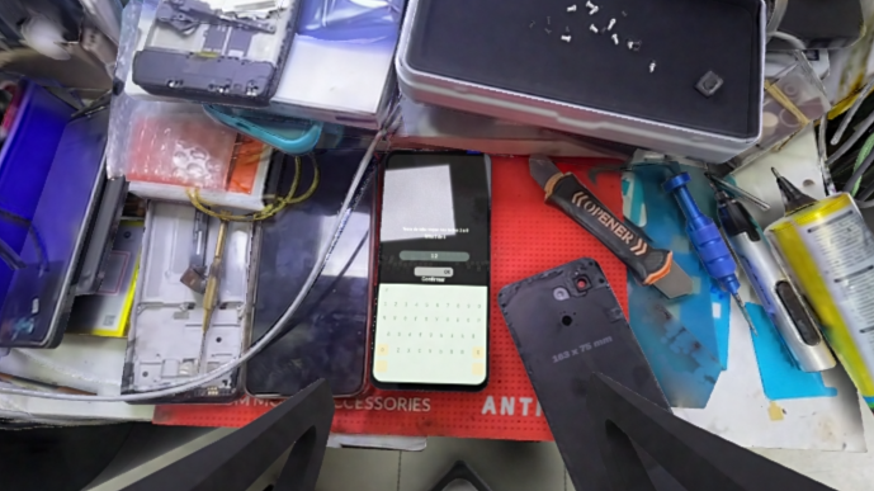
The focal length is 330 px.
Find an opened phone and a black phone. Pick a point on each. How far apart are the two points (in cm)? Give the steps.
Opened phone: pixel (247, 13), depth ≈ 17.2 cm
Black phone: pixel (448, 340), depth ≈ 20.5 cm
Gap in the image plane ≈ 20.8 cm
Depth gap = 20.5 - 17.2 = 3.3 cm
Distance = sqrt(gap in the image plane^2 + depth gap^2) = sqrt(20.8^2 + 3.3^2) = 21.1 cm
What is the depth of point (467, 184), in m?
0.223
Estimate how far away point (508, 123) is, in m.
0.190
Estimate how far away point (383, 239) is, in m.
0.217
